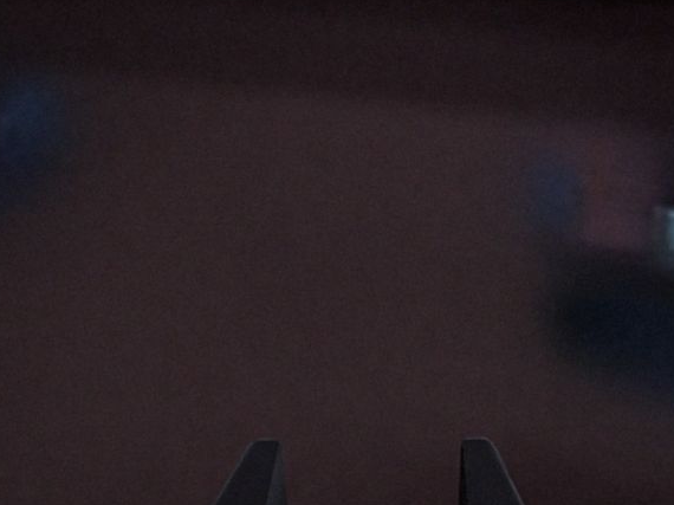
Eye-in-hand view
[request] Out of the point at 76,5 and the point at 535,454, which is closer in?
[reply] point at 535,454
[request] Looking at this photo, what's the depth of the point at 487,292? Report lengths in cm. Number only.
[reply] 98.5
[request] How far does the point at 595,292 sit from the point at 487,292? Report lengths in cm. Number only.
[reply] 9.3
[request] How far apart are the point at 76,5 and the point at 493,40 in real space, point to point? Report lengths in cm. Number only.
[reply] 40.2
